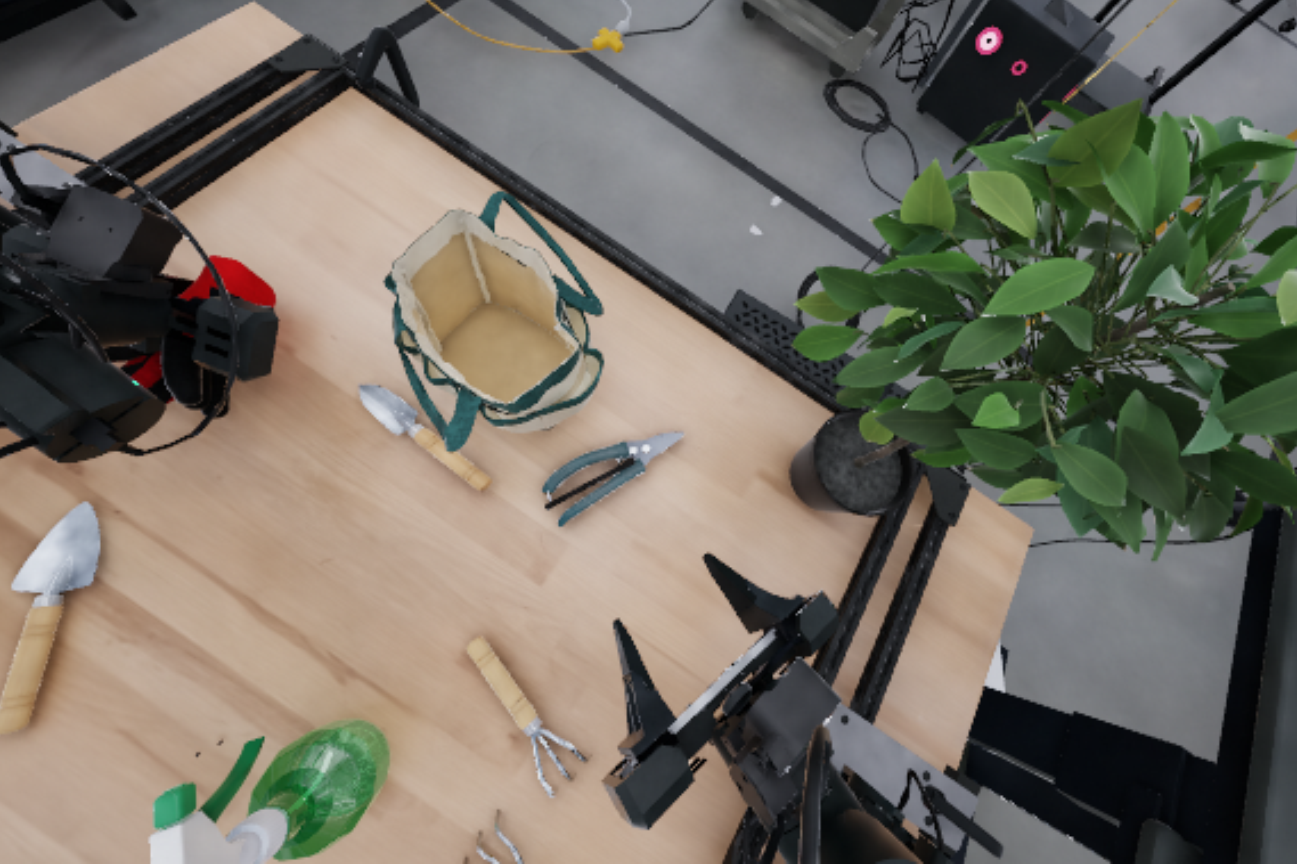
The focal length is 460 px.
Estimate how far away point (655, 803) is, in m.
0.250
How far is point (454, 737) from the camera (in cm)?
41.6
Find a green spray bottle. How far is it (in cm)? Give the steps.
Location: (308, 801)
Edge pixels: (152, 826), (387, 774)
Apparent span = √((387 - 152)² + (826 - 774)²) = 241 px
Real span ≈ 15.5 cm
Depth = focal length × real span / apparent span = 460 × 15.5 / 241 = 29.6 cm
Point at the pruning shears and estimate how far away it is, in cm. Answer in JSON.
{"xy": [630, 470], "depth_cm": 50.5}
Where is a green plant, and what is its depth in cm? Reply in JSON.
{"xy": [1122, 482], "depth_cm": 16.9}
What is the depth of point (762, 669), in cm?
31.6
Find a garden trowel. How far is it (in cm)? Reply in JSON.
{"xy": [80, 548], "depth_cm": 40.2}
